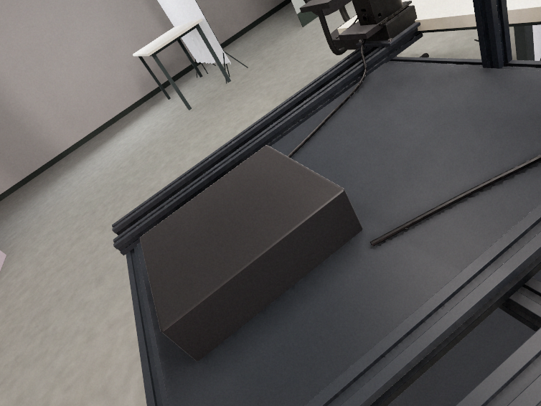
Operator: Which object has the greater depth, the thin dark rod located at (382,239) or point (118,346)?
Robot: point (118,346)
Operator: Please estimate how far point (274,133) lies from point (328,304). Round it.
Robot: 45 centimeters
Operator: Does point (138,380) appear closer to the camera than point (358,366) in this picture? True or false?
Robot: false
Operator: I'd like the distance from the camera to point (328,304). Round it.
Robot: 39 centimeters
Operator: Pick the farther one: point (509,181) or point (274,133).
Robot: point (274,133)
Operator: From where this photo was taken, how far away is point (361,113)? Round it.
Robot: 67 centimeters
